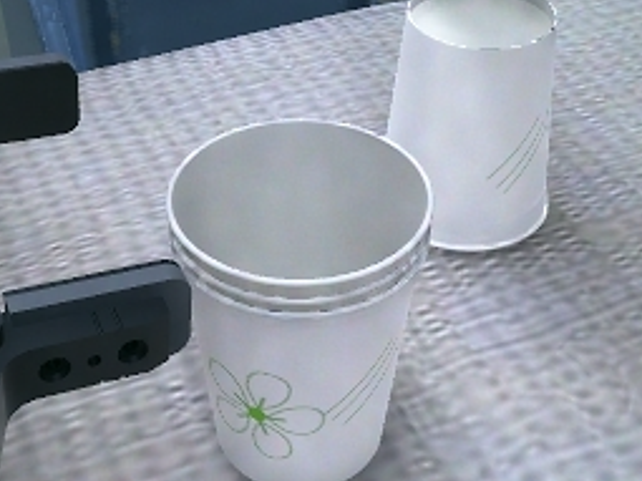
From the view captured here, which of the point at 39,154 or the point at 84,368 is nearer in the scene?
the point at 84,368

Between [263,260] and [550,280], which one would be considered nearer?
[263,260]

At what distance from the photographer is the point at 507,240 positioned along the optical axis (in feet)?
1.34

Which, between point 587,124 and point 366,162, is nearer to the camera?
point 366,162

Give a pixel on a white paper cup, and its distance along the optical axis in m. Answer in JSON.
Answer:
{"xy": [333, 363], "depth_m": 0.279}

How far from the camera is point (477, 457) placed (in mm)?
334

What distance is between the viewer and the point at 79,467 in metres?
0.33

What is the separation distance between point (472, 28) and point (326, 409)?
0.16 m

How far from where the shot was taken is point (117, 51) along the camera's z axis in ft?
2.22

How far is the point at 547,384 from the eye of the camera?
358 mm

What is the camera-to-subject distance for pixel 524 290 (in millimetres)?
393

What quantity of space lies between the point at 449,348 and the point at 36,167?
19.5 centimetres

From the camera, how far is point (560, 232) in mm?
419

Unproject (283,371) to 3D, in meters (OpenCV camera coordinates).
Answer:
(-0.010, 0.034, 0.279)

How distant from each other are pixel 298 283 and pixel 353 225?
7.0 centimetres

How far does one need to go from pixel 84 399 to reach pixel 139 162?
0.13m

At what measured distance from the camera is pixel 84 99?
489mm

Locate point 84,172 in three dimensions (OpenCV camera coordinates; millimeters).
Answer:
(-100, -29, 445)
